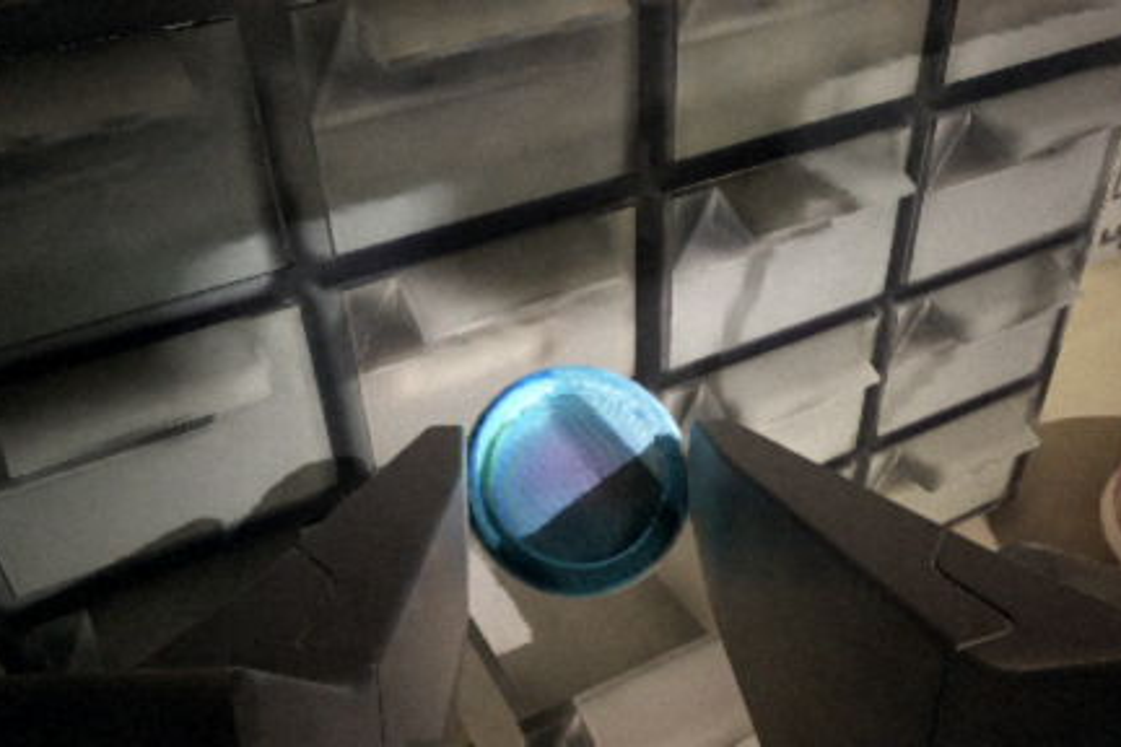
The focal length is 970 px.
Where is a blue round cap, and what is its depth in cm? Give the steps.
Pixel: (543, 439)
Opposite edges: (577, 366), (577, 599)
Size in the image = 599 - 366 = 233 px
Physical size ~ 2.6 cm
Depth = focal length * physical size / size in the image = 970 * 2.6 / 233 = 10.8 cm
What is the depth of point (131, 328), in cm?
12.0
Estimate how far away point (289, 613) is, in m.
0.07
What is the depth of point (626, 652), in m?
0.16
